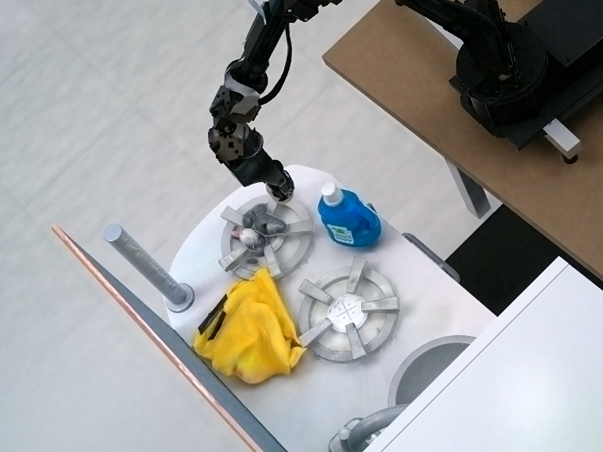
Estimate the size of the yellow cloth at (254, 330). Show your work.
Real size ≈ 12.6 cm
Opposite edges: (201, 356), (290, 314)
Size in the image = √((290 - 201)² + (356 - 314)²) = 98 px
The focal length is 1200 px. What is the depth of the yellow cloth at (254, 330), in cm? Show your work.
Distance from the camera = focal length · real size / size in the image = 1200 · 12.6 / 98 = 154.3 cm
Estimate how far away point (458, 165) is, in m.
1.446
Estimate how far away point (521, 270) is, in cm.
200.3
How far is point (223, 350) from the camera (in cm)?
149.1
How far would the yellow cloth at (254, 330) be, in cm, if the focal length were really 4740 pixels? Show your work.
Distance from the camera = focal length · real size / size in the image = 4740 · 12.6 / 98 = 609.4 cm
